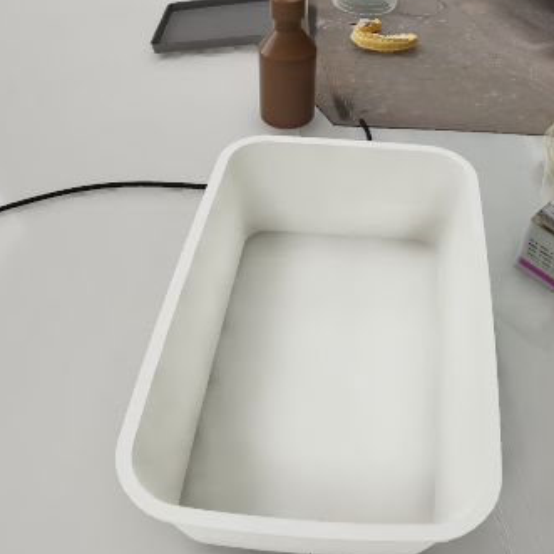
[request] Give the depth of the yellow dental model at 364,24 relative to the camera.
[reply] 45.2 cm.
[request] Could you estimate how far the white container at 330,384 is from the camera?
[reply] 24.1 cm.
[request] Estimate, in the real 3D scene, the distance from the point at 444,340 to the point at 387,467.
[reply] 6.3 cm.
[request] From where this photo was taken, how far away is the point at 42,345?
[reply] 25.9 cm.
